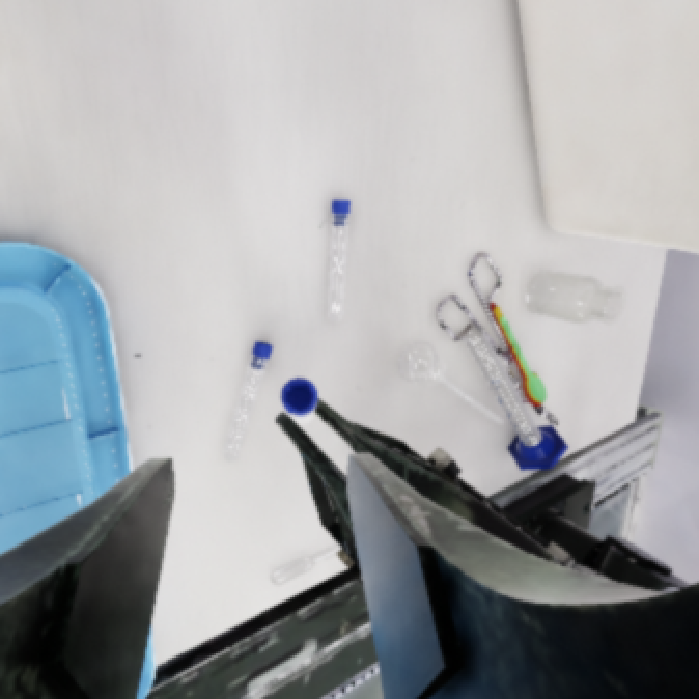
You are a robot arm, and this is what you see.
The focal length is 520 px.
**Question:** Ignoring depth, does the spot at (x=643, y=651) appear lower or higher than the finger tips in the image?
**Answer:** lower

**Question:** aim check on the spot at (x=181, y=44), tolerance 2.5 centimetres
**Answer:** nope

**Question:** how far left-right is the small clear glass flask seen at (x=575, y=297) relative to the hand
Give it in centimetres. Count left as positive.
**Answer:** -27.3

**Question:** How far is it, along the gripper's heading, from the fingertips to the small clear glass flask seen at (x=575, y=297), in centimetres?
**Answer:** 27.3

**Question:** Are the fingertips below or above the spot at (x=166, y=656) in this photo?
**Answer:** above

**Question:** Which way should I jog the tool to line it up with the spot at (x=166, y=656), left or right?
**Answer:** left

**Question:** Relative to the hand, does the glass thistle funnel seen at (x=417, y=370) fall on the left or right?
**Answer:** right

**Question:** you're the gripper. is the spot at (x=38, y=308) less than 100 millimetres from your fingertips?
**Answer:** nope

